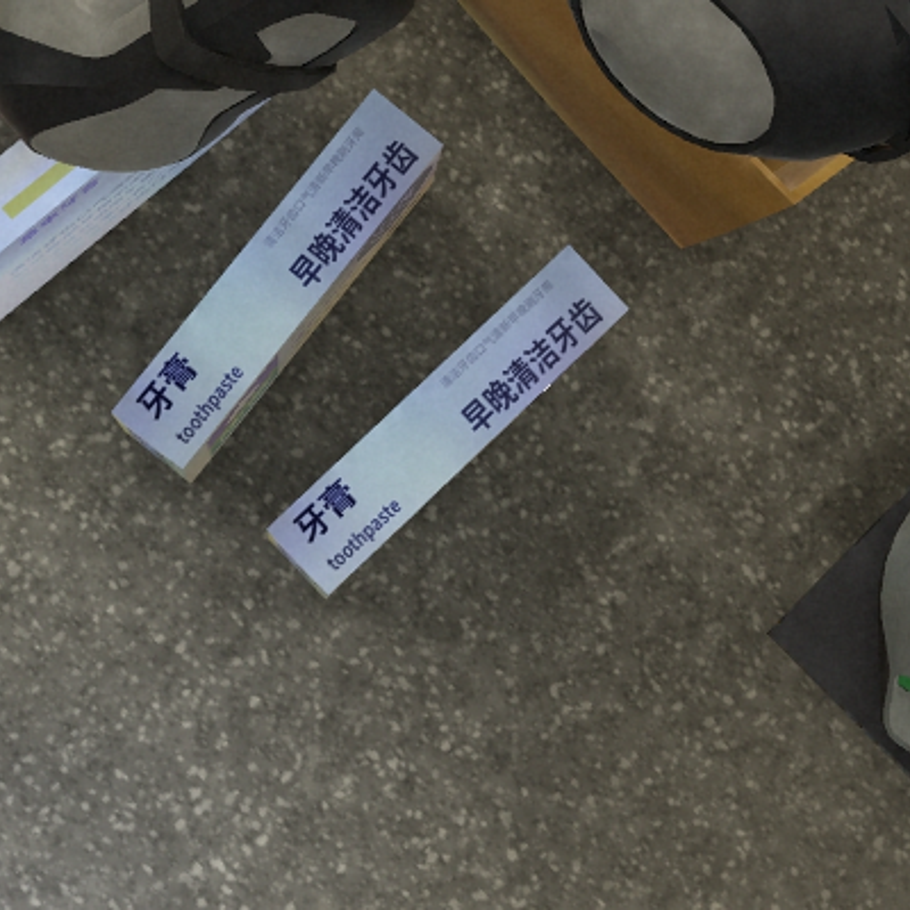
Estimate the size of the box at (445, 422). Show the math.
Physical size ≈ 23.1 cm
Opposite edges: (293, 566), (600, 277)
Size in the image = sqrt((600 - 293)^2 + (566 - 277)^2) = 422 px
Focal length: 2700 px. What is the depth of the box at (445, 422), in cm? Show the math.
Distance = focal length * physical size / size in the image = 2700 * 23.1 / 422 = 147.8 cm
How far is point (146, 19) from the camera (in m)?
0.994
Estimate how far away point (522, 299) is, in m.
1.491
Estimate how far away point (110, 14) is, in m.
1.031
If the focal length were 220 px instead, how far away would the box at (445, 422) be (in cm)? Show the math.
Distance = focal length * physical size / size in the image = 220 * 23.1 / 422 = 12.0 cm
